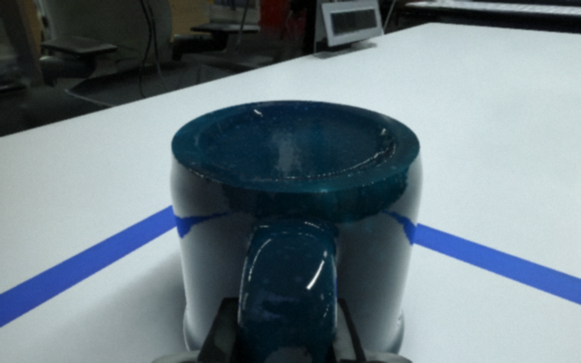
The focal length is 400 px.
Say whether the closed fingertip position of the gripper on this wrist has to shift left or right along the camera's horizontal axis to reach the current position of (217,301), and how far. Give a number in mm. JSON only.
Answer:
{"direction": "left", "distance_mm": 24}

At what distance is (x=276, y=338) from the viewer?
9.3 centimetres

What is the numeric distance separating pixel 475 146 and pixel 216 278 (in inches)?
13.18

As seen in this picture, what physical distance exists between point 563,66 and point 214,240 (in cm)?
84.1

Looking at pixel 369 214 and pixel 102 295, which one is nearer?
pixel 369 214

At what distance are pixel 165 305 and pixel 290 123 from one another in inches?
4.36

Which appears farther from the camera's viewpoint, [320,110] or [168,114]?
[168,114]

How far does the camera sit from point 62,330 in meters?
0.19

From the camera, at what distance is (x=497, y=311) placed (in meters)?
0.20

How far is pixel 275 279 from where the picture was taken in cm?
9.7

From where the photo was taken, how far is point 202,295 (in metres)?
0.15

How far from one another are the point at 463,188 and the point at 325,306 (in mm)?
257

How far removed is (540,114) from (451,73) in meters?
0.22

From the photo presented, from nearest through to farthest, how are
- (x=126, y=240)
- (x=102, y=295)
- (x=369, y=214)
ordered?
(x=369, y=214)
(x=102, y=295)
(x=126, y=240)

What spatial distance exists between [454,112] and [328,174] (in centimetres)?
41.2

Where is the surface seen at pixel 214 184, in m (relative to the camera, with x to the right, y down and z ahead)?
(-0.023, 0.001, 0.120)

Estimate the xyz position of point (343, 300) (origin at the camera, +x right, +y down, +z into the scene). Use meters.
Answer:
(0.016, 0.035, 0.118)

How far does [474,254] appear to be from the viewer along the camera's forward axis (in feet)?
0.79

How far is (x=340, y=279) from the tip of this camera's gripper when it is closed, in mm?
23

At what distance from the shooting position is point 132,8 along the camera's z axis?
1.38 metres

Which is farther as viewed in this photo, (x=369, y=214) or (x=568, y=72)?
(x=568, y=72)

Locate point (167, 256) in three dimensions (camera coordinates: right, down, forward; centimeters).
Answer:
(-7.2, 4.4, 23.6)

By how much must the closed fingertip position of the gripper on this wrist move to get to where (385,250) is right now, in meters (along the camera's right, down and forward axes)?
(0.033, -0.023, 0.008)

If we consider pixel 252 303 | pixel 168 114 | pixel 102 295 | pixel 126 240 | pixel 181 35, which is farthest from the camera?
pixel 181 35

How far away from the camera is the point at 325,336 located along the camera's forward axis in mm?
94

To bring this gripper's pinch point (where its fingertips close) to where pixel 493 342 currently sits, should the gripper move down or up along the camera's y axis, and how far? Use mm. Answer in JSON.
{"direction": "down", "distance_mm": 29}

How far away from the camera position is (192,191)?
0.13m
